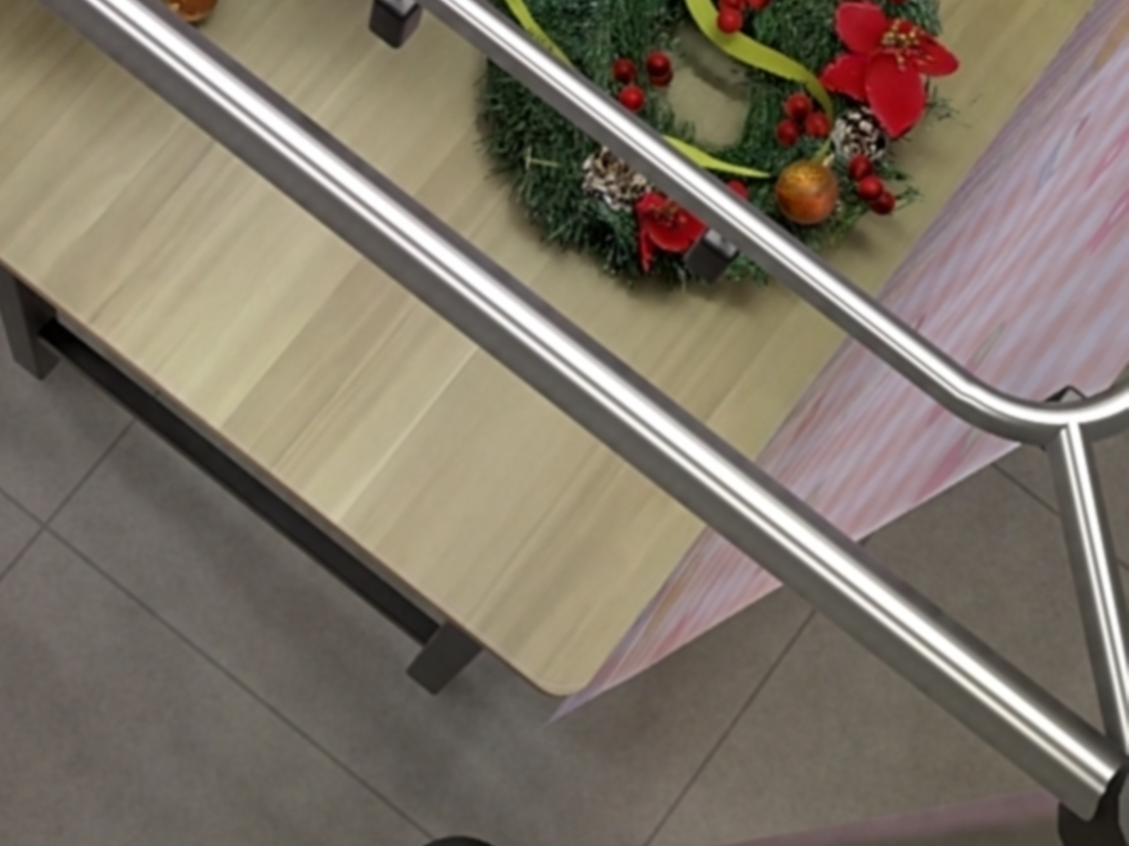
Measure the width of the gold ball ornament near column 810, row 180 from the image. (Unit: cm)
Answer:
4
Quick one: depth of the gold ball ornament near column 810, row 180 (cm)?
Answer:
149
